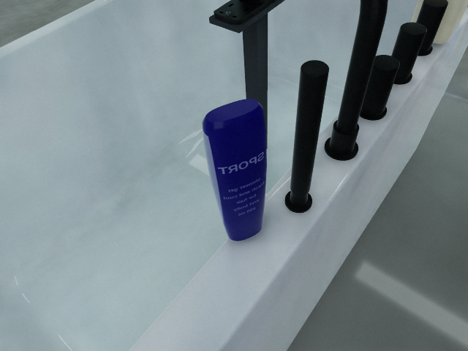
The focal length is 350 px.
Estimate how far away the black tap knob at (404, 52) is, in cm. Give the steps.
Physical span ≈ 3.6 cm
Edge pixels: (393, 49), (416, 56)
Apparent span = √((416 − 393)² + (56 − 49)²) = 24 px
Depth = focal length × physical span ÷ apparent span = 350 × 3.6 ÷ 24 = 52.5 cm
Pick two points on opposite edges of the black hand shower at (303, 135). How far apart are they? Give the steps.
Physical span ≈ 2.3 cm
Edge pixels: (294, 134), (317, 137)
Apparent span = √((317 − 294)² + (137 − 134)²) = 23 px
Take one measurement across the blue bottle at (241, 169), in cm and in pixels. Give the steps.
Physical span ≈ 5.6 cm
Edge pixels: (209, 174), (266, 166)
Apparent span = √((266 − 209)² + (174 − 166)²) = 58 px
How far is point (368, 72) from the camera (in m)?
0.380
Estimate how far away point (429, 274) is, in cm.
94.4
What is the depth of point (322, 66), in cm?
28.7
